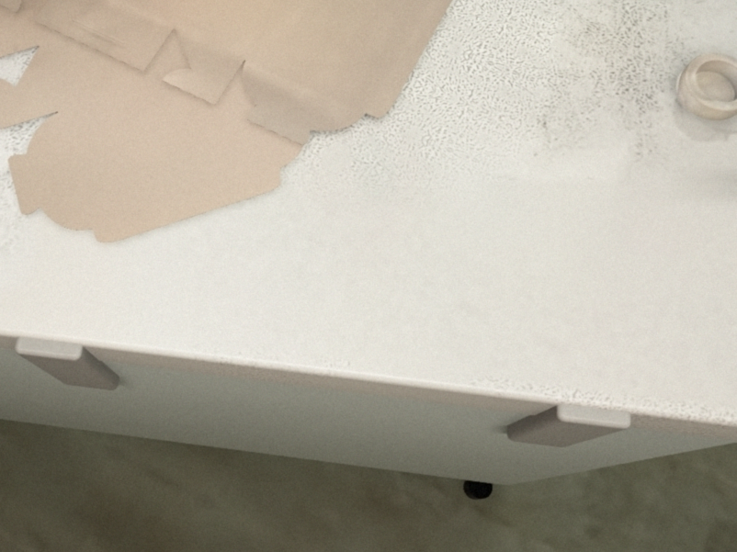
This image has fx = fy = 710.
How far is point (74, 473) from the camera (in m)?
1.404
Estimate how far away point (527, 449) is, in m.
0.857
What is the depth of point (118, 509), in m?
1.379
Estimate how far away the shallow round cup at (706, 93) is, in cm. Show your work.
True size: about 6.2 cm
Opposite edges: (706, 53), (706, 119)
Size in pixels = 119 - 53 = 66 px
Depth = focal length * true size / size in pixels = 710 * 6.2 / 66 = 66.7 cm
